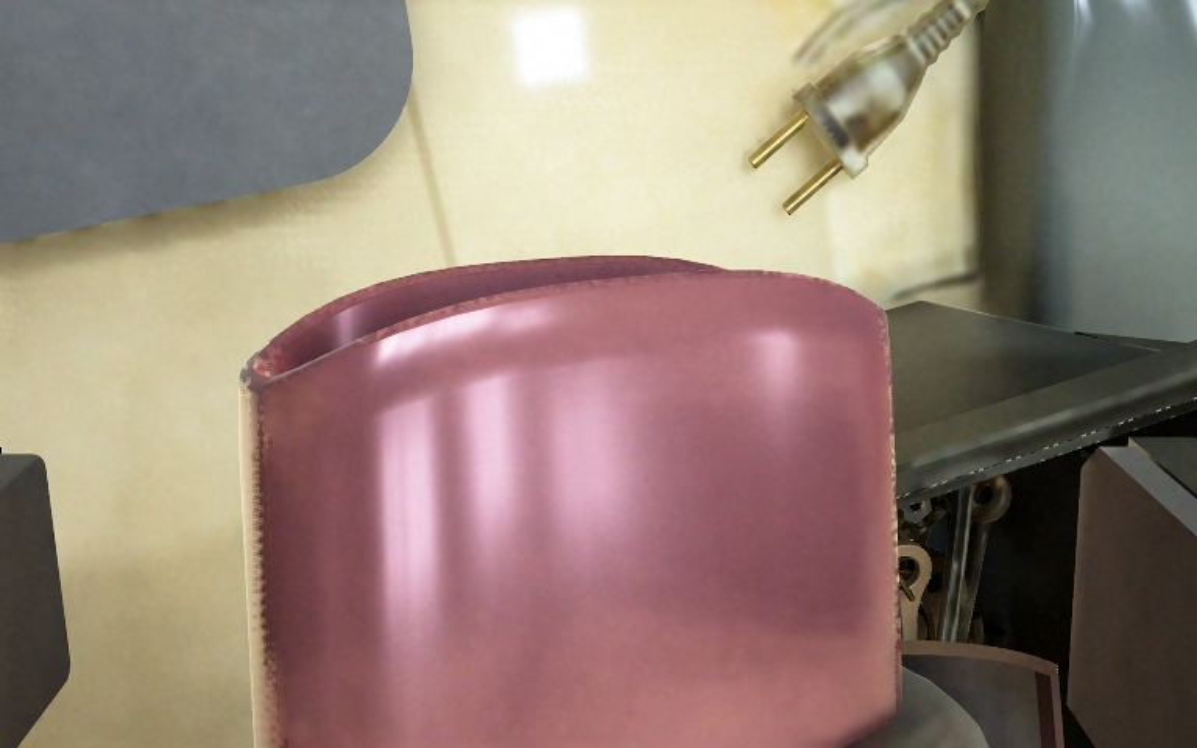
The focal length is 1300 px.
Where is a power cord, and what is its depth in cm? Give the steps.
Position in the image: (879, 100)
Opposite edges: (835, 66), (903, 119)
Span in the image = √((903 - 835)² + (119 - 66)²) = 86 px
True span ≈ 2.6 cm
Distance = focal length · true span / span in the image = 1300 · 2.6 / 86 = 39.3 cm
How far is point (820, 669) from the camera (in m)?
0.073
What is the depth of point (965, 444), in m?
0.296
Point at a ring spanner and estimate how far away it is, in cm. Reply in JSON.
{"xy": [962, 519], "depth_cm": 42.2}
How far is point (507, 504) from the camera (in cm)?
6.3
